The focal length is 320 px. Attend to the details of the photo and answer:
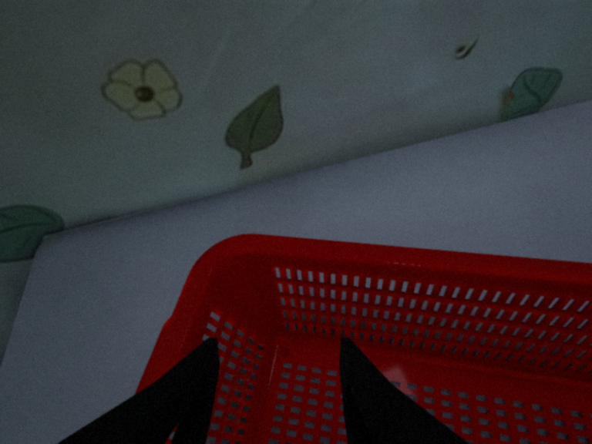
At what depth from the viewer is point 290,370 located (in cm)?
25.4

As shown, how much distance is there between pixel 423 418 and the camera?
2.62 inches

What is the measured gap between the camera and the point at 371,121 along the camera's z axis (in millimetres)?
373

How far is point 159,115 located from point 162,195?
0.11m

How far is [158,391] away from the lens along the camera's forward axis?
0.252ft

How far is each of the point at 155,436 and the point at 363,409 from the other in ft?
0.16

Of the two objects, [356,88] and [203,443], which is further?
[356,88]

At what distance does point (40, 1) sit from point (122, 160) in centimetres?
13.7

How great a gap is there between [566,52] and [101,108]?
0.48 meters

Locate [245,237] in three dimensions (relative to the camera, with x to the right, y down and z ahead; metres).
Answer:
(-0.033, 0.010, 0.212)

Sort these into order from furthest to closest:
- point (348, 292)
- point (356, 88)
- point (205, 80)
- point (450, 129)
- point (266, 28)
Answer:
point (450, 129) → point (356, 88) → point (205, 80) → point (266, 28) → point (348, 292)

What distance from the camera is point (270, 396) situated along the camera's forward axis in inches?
9.63

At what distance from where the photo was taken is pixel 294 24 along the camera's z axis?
0.810 feet

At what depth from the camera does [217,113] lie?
11.59 inches

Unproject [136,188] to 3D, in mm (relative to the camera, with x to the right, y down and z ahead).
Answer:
(-171, -36, 344)

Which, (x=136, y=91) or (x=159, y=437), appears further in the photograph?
(x=136, y=91)

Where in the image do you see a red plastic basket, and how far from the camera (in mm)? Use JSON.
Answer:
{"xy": [227, 272], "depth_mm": 208}

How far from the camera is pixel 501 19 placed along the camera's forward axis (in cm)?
30.0
